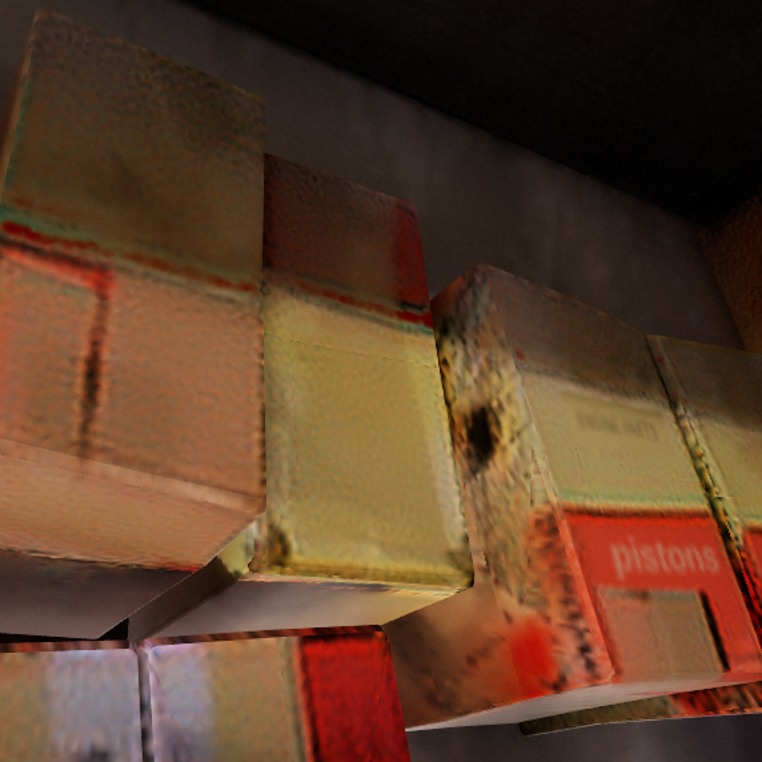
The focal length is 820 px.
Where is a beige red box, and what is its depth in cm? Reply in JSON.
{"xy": [40, 512], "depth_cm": 15.7}
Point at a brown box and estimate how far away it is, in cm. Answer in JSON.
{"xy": [748, 251], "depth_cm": 53.6}
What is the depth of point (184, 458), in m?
0.155
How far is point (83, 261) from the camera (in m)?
0.166
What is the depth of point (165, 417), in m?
0.158
